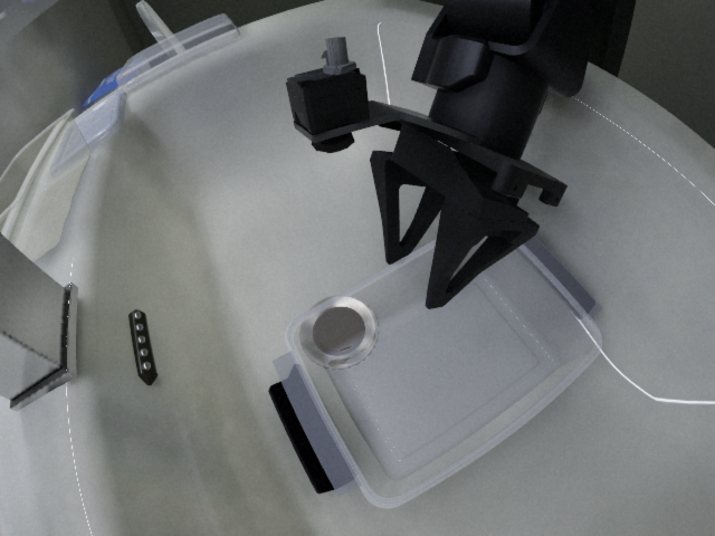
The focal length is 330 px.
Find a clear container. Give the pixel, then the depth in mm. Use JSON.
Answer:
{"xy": [392, 431], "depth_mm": 192}

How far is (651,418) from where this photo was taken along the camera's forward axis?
141 millimetres

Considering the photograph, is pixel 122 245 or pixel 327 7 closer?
pixel 122 245

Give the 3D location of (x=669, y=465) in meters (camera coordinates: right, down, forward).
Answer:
(0.196, 0.124, 0.111)

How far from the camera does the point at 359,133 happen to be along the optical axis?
0.347m

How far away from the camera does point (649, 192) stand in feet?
0.478

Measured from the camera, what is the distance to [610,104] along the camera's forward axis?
0.153 m

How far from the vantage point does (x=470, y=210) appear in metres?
0.134

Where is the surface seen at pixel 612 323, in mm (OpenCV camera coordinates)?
(178, 39, 179)

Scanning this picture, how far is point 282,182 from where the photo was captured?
0.332 m

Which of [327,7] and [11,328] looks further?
[327,7]

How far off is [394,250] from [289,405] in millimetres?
123

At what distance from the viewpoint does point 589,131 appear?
17.1cm

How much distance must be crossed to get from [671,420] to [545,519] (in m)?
0.107

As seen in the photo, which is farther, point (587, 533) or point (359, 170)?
point (359, 170)

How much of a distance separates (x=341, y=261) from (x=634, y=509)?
0.943 ft

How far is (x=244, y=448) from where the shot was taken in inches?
6.53

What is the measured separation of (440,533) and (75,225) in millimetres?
296
